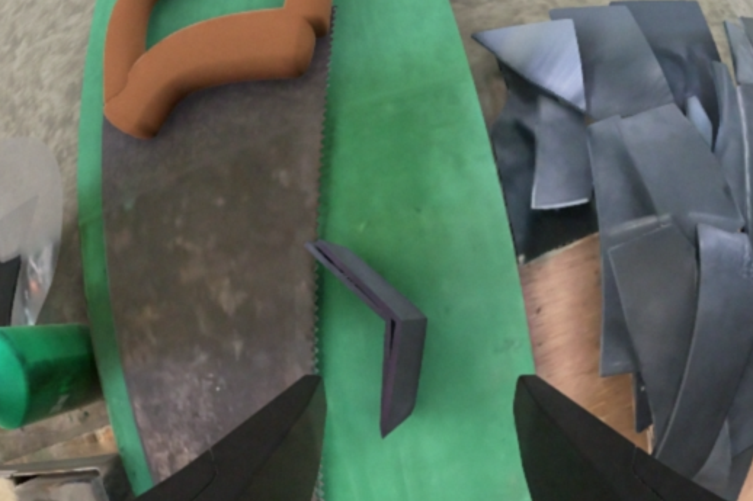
[request] From fingertips to the black rubber strip at x=403, y=357, what's the distance?
[A] 0.23 metres
[B] 0.06 metres
[C] 0.12 metres
[reply] B
[request] Operator check: the dark grey strip at x=731, y=343 left or right of TCP?
[A] left
[B] right
[reply] B
[request] From fingertips to the green plastic bottle at x=45, y=355, what's the distance?
[A] 0.70 metres
[B] 0.20 metres
[C] 0.37 metres
[D] 1.32 metres
[reply] B
[request] How far in front of the tool tip does the rusty hand saw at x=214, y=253 sit along the tool axis, ignoring sideways offset?
[A] 0.02 metres
[B] 0.10 metres
[C] 0.20 metres
[D] 0.05 metres
[reply] B
[request] Move the end effector until it points at the rusty hand saw — how far in each direction, sideways and vertical?
[A] 0.09 metres right / 0.00 metres up
[B] 0.09 metres left / 0.00 metres up
[reply] B
[request] How much approach distance remains between the fingertips and the dark grey strip at x=731, y=343?
[A] 0.02 metres
[B] 0.04 metres
[C] 0.01 metres
[reply] B
[request] quick check: the spot at x=588, y=199 left or right of the tool tip
[A] right
[B] left
[reply] A
[request] Say whether the spot at x=215, y=113 is less than 0.42 metres from the pincer tips.
[A] Yes
[B] No
[reply] A
